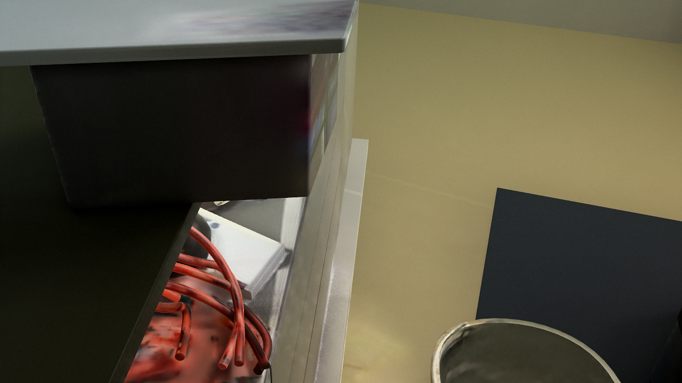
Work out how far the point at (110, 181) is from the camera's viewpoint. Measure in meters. It's 0.430 m away.
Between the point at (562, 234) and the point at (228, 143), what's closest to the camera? Looks like the point at (228, 143).
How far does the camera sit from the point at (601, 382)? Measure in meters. Maybe 1.187 m.
